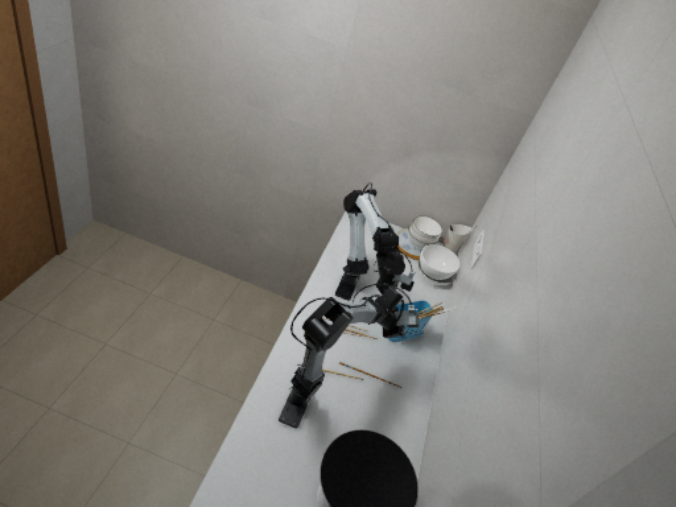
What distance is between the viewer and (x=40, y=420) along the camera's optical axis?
2.224 meters

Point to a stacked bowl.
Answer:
(432,227)

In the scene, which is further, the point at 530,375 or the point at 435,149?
the point at 435,149

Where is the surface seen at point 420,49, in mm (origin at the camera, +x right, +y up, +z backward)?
(330, 815, -2006)

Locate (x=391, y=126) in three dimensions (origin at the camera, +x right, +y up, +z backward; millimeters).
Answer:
(238, 567, -2234)

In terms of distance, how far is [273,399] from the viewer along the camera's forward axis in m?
1.667

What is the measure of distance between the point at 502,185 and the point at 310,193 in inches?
37.50

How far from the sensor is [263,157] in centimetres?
253.4

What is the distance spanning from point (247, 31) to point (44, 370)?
1.838 metres

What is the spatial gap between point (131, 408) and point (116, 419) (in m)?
0.076

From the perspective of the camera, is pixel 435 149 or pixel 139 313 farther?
pixel 139 313

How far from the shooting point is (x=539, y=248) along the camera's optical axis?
1322 mm

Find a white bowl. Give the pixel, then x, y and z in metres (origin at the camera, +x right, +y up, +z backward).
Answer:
[439,264], at (0.476, -0.053, -2.365)

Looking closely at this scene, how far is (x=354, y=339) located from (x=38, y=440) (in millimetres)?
1450

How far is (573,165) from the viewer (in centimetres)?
132.0

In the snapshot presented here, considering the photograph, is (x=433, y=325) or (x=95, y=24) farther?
(x=95, y=24)

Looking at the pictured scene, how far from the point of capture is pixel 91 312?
8.836ft

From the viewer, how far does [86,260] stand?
293.9 centimetres

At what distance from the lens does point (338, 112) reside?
227.0 centimetres
